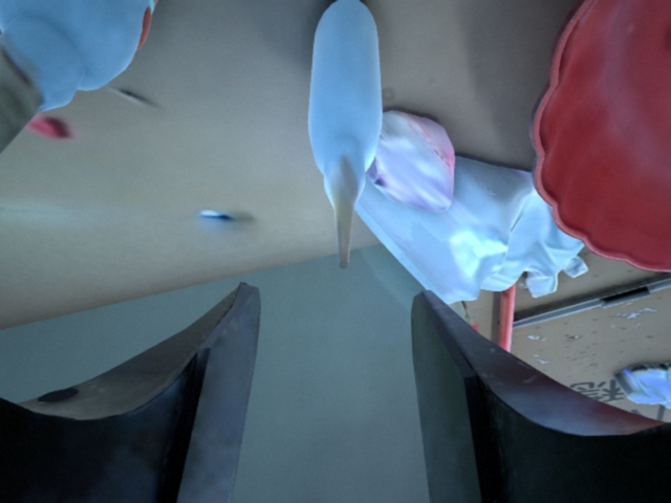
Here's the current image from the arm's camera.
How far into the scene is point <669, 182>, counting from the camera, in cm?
24.7 cm
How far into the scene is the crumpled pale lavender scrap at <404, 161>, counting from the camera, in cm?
24.1 cm
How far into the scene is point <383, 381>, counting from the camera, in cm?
27.3 cm
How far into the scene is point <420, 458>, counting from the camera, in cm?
24.7 cm
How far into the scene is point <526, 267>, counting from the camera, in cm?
30.5 cm
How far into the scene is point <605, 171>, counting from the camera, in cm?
23.2 cm
